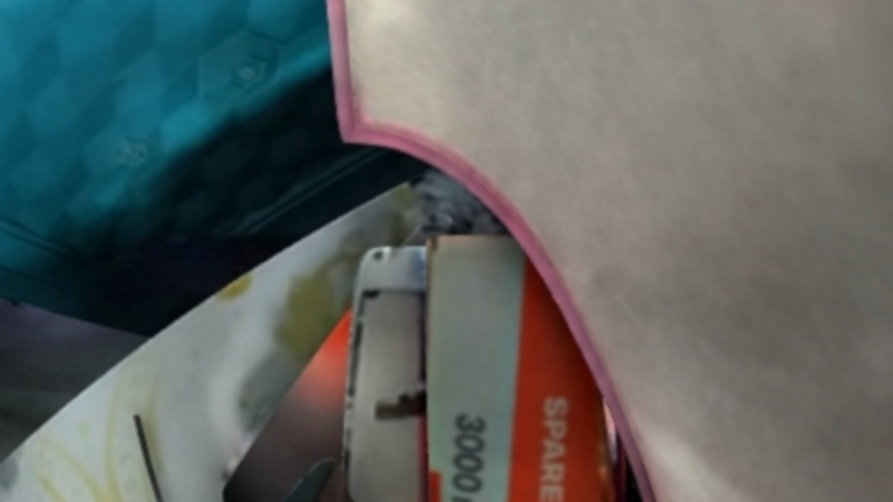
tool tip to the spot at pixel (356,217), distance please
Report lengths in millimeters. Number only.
86
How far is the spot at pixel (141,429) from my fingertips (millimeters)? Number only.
119
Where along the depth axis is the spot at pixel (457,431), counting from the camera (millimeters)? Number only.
112
